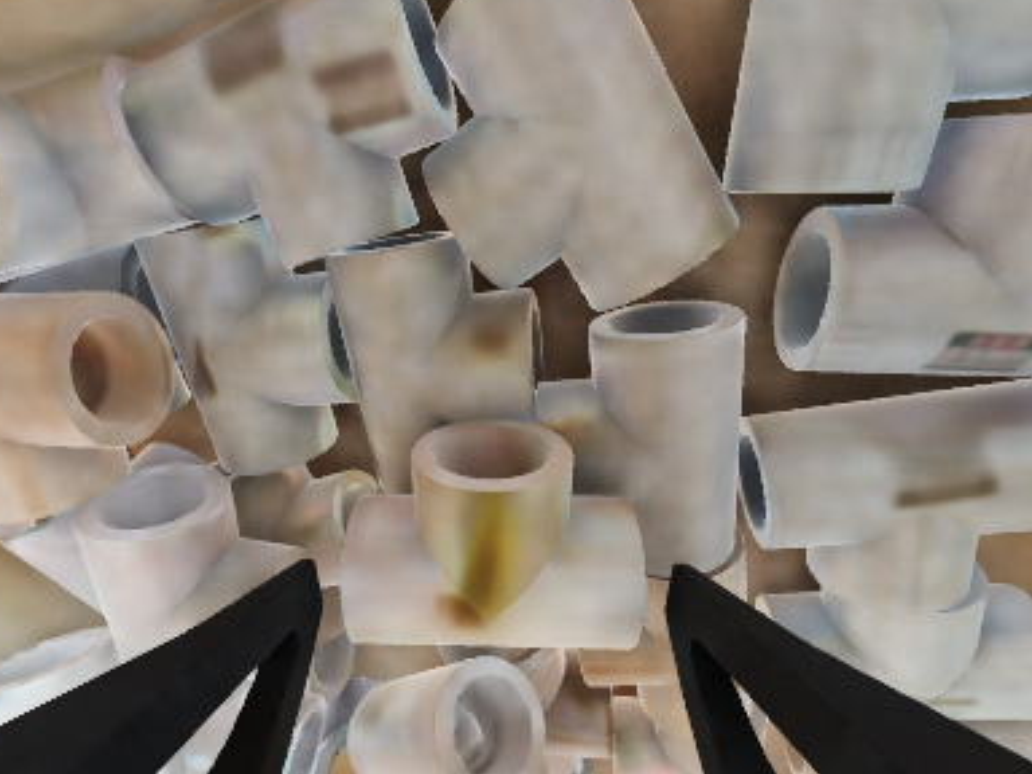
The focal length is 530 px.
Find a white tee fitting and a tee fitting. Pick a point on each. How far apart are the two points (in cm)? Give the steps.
White tee fitting: pixel (444, 581), depth ≈ 10.6 cm
Tee fitting: pixel (530, 162), depth ≈ 9.6 cm
Difference in the image plane ≈ 8.1 cm
Depth difference = 10.6 - 9.6 = 1.0 cm
Straight-line distance = sqrt(difference in the image plane^2 + depth difference^2) = sqrt(8.1^2 + 1.0^2) = 8.2 cm
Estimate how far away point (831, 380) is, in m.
0.135
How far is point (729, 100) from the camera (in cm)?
11.4
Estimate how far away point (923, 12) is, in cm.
7.8
